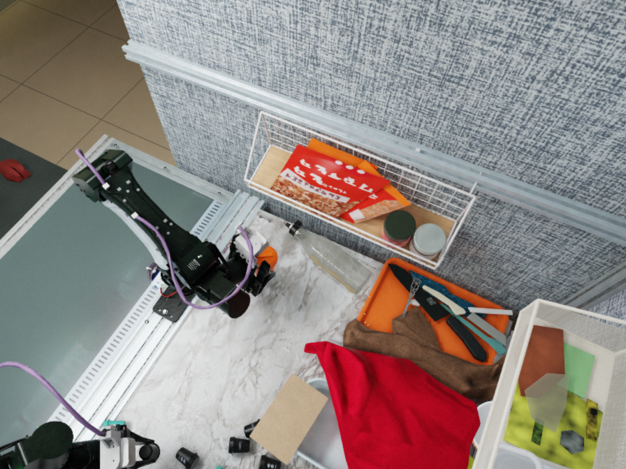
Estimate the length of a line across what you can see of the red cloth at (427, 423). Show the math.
Physical size ≈ 28.6 cm
Opposite edges: (343, 449), (477, 409)
Apparent size = sqrt((477 - 343)^2 + (449 - 409)^2) = 140 px
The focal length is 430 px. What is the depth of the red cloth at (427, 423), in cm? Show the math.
Distance from the camera = focal length * physical size / apparent size = 430 * 28.6 / 140 = 87.8 cm
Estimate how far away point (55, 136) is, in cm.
232.2
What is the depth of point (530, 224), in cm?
81.7
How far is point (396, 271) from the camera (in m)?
1.08
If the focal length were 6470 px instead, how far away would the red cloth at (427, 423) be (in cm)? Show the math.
Distance from the camera = focal length * physical size / apparent size = 6470 * 28.6 / 140 = 1321.7 cm
